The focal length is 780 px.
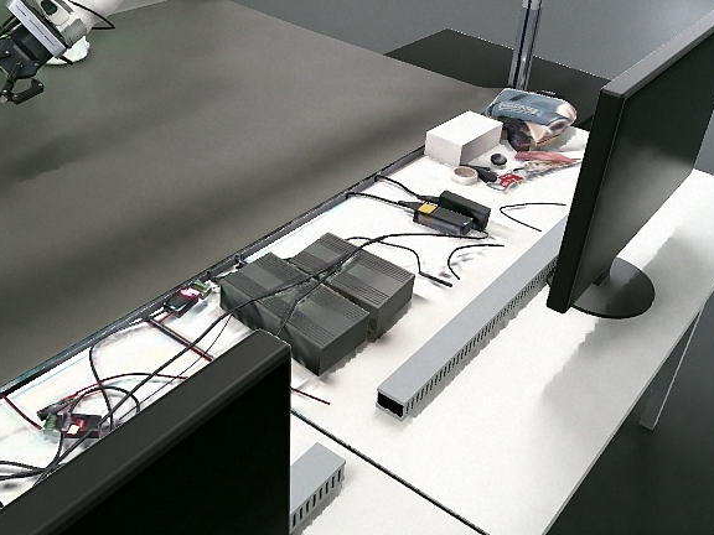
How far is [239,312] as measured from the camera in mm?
1277

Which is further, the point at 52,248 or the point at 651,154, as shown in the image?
the point at 52,248

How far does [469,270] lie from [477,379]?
0.956ft

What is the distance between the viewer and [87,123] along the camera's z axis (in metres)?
1.817

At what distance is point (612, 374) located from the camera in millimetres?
1234

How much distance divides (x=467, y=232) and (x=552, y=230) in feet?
0.542

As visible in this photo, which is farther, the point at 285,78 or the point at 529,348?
the point at 285,78

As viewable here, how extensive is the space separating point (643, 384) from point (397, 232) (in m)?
0.556

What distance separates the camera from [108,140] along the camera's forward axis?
5.758 ft

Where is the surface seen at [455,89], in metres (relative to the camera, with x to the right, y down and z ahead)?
(0.270, -0.486, 2.114)

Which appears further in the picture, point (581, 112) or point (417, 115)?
point (581, 112)

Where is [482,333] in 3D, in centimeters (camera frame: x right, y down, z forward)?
(20.7, 10.9, 126.8)

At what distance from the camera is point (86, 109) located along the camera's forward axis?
187.3 centimetres

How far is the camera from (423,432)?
1.114 m

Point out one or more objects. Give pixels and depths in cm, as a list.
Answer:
- white box [455,144]: 173.9 cm
- bag [542,123]: 186.3 cm

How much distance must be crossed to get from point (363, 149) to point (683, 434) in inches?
47.67

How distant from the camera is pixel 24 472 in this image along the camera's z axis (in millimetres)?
1010

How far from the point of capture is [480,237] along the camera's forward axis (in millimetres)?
1539
